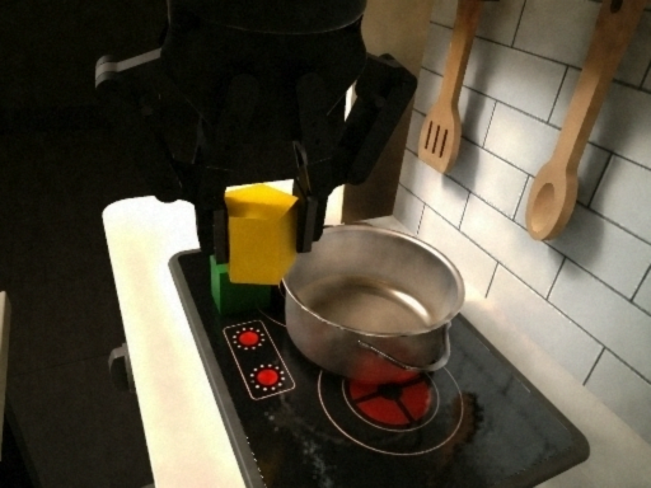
The estimated depth of the wooden slotted spatula seen at column 445, row 139 from the camera is 38.6 centimetres.
The estimated distance from the spot at pixel column 441, row 273 to the silver metal pot seen at column 390, row 308 is 5.1 centimetres.
Between the wooden spoon seen at column 613, row 26 and the silver metal pot seen at column 390, row 308, the one that lies farther from the camera is the silver metal pot.
The distance between the lens and the spot at pixel column 589, row 351 is 32.3 centimetres.
Along the camera's viewing axis, the yellow block seen at column 258, row 226 is 23.7 centimetres out.
